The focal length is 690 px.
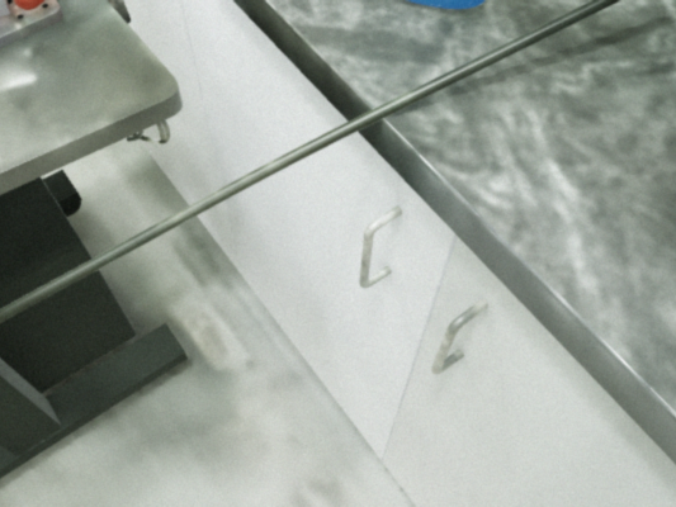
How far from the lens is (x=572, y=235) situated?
426mm

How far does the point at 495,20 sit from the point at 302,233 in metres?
0.363

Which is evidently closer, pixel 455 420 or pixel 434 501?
pixel 455 420

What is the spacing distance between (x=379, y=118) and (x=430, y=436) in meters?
0.468

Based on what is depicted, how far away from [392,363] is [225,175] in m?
0.374

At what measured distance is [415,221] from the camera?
536 millimetres

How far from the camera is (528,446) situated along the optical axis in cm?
58.5

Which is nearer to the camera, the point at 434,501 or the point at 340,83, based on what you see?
the point at 340,83

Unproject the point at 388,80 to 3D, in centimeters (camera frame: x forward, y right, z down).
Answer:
(48.6, 3.6, -12.3)

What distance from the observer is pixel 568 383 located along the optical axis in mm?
470

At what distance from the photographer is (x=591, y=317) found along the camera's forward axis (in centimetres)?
39.8

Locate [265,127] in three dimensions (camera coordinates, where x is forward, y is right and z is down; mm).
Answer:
(714, -75, -131)

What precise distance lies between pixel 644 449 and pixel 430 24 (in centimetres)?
33.0

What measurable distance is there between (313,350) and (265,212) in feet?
0.964

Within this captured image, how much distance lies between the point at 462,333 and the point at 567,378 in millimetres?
121

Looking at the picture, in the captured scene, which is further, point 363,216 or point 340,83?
point 363,216

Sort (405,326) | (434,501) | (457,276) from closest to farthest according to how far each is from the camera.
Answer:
(457,276) → (405,326) → (434,501)

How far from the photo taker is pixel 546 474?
0.585 m

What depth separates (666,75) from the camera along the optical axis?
0.494 metres

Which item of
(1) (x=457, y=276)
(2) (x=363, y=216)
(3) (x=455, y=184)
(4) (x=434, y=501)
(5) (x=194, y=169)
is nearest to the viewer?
(3) (x=455, y=184)

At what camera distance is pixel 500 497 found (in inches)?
28.17

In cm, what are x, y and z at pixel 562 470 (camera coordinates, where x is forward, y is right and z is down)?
(55.3, 18.1, 17.5)

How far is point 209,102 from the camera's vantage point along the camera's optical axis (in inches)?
32.95
